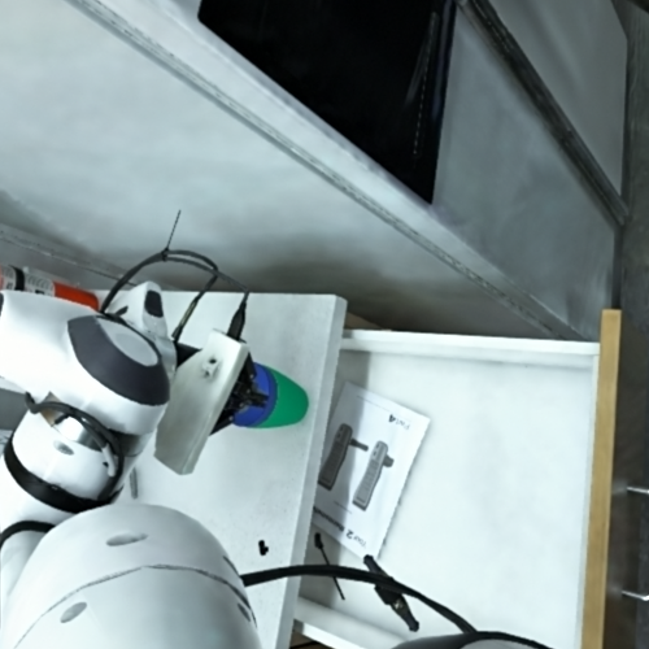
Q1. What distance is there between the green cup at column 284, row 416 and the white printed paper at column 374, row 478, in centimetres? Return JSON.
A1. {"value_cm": 21.5}

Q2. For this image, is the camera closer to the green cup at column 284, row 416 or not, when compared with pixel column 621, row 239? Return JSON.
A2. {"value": true}

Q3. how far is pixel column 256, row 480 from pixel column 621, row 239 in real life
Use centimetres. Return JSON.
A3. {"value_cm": 108.7}

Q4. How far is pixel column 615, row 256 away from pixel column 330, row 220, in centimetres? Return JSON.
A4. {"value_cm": 94.1}

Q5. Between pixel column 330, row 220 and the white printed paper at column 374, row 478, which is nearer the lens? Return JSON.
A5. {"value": "pixel column 330, row 220"}

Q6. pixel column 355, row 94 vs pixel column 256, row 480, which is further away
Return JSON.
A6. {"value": "pixel column 256, row 480"}

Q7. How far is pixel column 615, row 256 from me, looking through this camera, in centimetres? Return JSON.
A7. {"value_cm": 144.9}

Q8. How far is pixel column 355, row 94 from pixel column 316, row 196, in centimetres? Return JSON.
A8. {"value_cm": 13.9}

